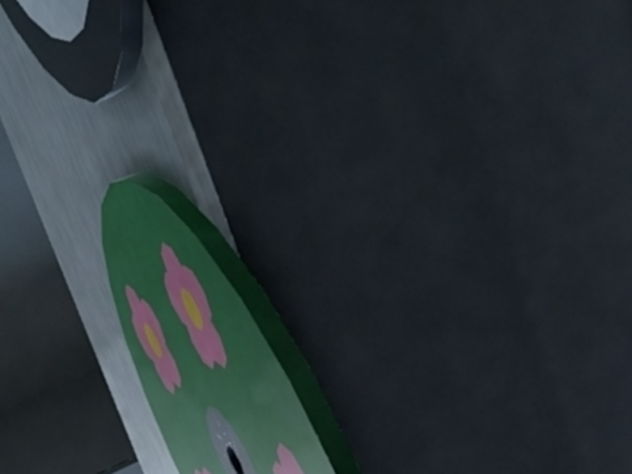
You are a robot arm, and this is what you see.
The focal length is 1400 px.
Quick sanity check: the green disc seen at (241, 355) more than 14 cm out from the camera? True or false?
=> true
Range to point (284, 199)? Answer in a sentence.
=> The distance from the camera to point (284, 199) is 24.8 cm.
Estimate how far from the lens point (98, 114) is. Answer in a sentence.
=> The range from the camera to point (98, 114) is 27.8 cm.
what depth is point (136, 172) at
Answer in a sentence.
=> The depth at point (136, 172) is 27.0 cm.
